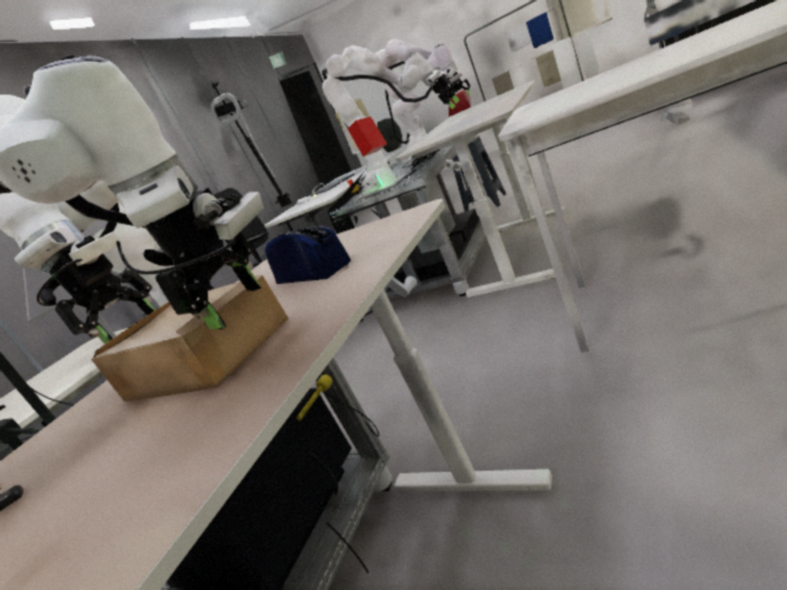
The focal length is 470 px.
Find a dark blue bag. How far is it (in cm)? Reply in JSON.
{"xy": [298, 261], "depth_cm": 96.6}
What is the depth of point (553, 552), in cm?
117.0
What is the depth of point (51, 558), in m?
0.449
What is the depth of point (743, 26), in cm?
141.8
